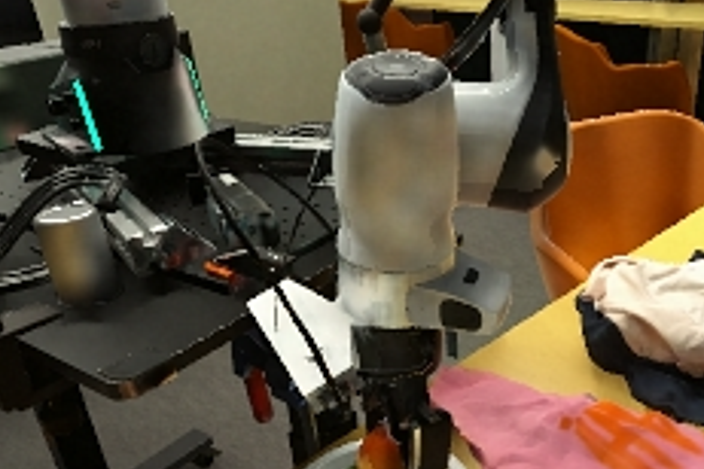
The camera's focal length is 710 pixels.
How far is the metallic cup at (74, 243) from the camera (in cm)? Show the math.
Physical span: about 9.7 cm
Edges: (61, 204), (95, 307)
Apparent span = sqrt((95 - 61)^2 + (307 - 204)^2) = 108 px
Depth = focal length * physical span / apparent span = 710 * 9.7 / 108 = 63.8 cm
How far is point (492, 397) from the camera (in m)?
0.713
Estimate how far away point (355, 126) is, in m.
0.452
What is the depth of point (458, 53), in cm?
58.6
